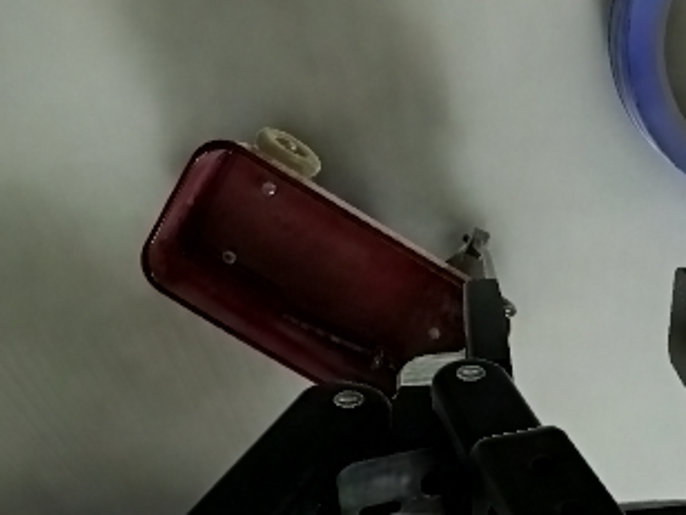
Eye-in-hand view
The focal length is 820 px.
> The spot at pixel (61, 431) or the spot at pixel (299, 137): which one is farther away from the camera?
The spot at pixel (61, 431).
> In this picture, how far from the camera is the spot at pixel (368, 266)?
243 mm.
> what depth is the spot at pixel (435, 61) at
243 mm.
